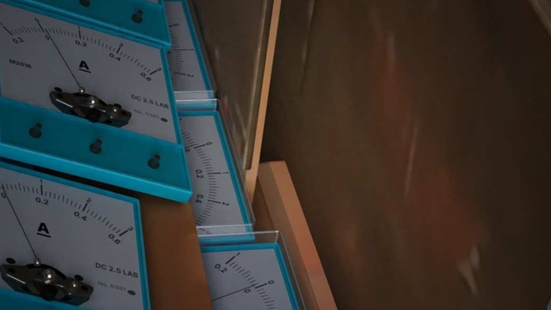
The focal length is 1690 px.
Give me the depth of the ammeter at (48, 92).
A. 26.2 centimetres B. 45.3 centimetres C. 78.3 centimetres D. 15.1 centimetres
C. 78.3 centimetres
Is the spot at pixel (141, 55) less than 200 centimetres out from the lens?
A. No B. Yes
B. Yes
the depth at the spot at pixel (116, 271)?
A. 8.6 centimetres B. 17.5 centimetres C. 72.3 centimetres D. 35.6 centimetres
C. 72.3 centimetres
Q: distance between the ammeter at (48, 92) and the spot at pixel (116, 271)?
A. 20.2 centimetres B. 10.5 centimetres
B. 10.5 centimetres
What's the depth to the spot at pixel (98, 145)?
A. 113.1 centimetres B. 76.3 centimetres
B. 76.3 centimetres
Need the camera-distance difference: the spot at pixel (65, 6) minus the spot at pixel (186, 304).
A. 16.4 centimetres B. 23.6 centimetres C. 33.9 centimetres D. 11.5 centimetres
D. 11.5 centimetres
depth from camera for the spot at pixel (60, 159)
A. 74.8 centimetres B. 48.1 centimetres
A. 74.8 centimetres
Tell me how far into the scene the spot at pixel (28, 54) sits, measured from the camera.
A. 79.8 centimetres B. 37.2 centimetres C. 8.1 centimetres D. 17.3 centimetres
A. 79.8 centimetres
